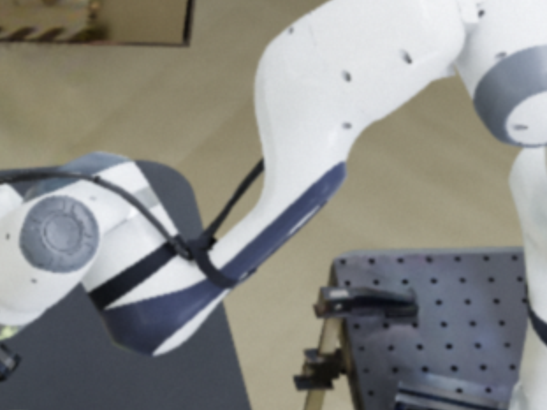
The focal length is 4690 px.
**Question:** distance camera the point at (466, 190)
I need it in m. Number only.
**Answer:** 5.99

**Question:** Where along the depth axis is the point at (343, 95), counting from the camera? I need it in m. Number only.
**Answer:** 4.02

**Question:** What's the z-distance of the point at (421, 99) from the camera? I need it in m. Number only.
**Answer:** 6.10

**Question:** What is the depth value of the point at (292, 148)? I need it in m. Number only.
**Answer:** 4.05

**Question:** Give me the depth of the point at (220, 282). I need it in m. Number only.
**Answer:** 4.09

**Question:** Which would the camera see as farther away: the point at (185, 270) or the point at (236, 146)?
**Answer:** point at (236, 146)

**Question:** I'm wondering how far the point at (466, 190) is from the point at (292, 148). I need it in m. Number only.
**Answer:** 1.96

